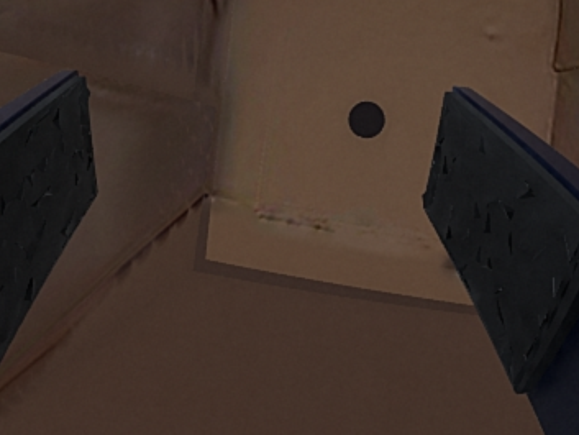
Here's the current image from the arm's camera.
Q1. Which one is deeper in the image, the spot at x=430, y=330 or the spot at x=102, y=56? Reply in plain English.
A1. The spot at x=430, y=330 is more distant.

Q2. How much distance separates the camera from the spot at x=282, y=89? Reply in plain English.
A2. 36.7 cm from the camera.

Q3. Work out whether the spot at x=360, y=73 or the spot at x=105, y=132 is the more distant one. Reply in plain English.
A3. The farther one is the spot at x=360, y=73.

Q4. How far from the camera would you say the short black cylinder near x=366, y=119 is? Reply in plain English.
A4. Around 35.5 cm.

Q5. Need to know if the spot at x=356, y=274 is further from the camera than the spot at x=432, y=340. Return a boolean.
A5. true

